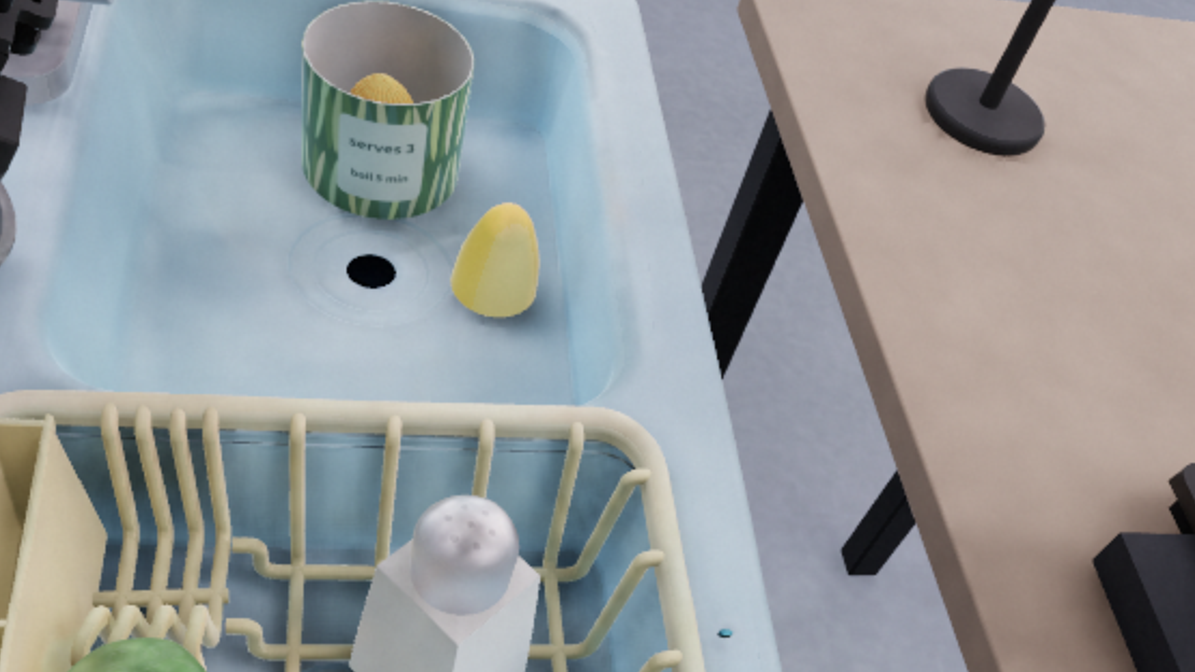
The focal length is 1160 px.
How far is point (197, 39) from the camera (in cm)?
45.6
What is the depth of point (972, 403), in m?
0.537
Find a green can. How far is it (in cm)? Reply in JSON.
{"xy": [352, 160], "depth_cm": 42.7}
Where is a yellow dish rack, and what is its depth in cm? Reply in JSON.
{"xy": [18, 528], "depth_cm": 31.6}
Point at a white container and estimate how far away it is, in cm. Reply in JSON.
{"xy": [446, 653], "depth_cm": 28.1}
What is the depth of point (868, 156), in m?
0.637
